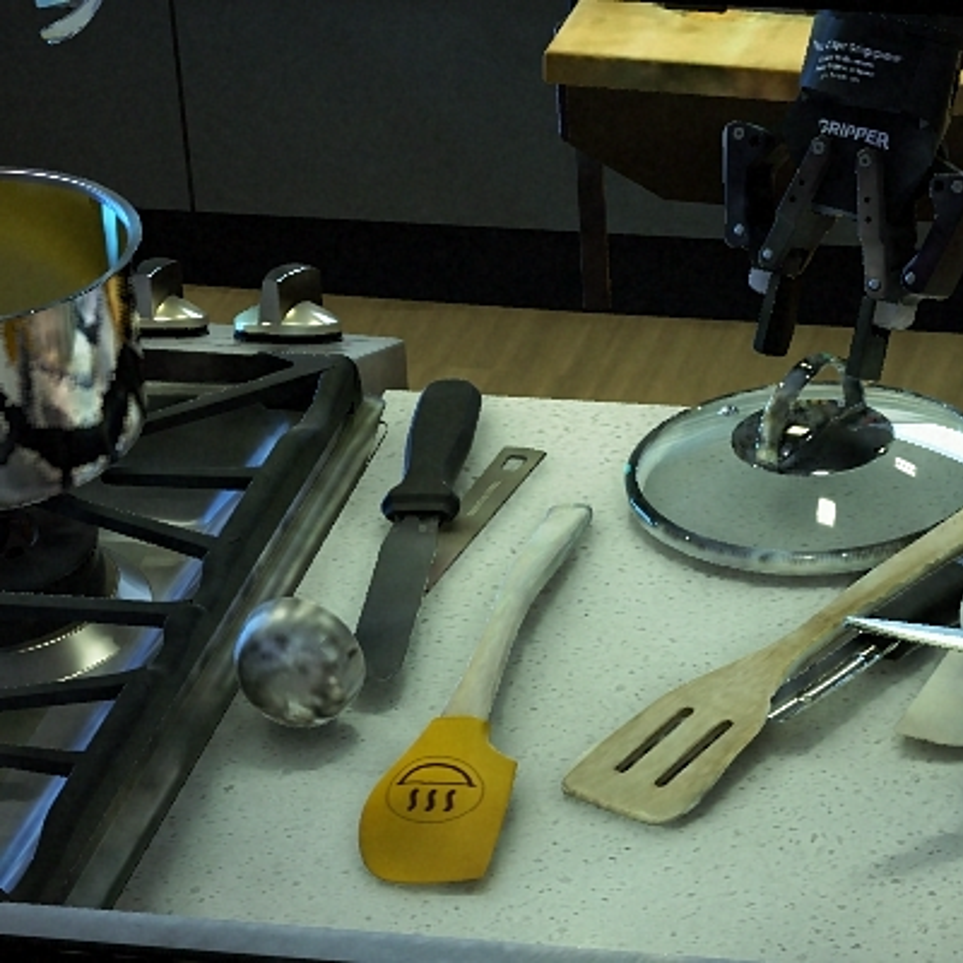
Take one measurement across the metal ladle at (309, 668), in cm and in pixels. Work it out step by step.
Physical size ≈ 5.8 cm
Endpoints: (238, 633), (358, 693)
Apparent size = √((358 - 238)² + (693 - 633)²) = 134 px
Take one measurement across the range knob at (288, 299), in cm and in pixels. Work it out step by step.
Physical size ≈ 4.0 cm
Endpoints: (288, 264), (288, 344)
Apparent size = 344 - 264 = 80 px
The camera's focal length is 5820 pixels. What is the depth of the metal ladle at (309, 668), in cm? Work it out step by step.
Depth = focal length · physical size / apparent size = 5820 · 5.8 / 134 = 251.9 cm
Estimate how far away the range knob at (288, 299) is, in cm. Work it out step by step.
Depth = focal length · physical size / apparent size = 5820 · 4.0 / 80 = 291.0 cm
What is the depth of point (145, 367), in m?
2.777
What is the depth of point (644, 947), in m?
2.373
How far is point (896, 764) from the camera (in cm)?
249.2
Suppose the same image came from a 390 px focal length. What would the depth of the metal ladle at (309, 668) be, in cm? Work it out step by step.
Depth = focal length · physical size / apparent size = 390 · 5.8 / 134 = 16.9 cm
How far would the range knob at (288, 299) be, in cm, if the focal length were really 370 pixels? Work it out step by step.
Depth = focal length · physical size / apparent size = 370 · 4.0 / 80 = 18.5 cm
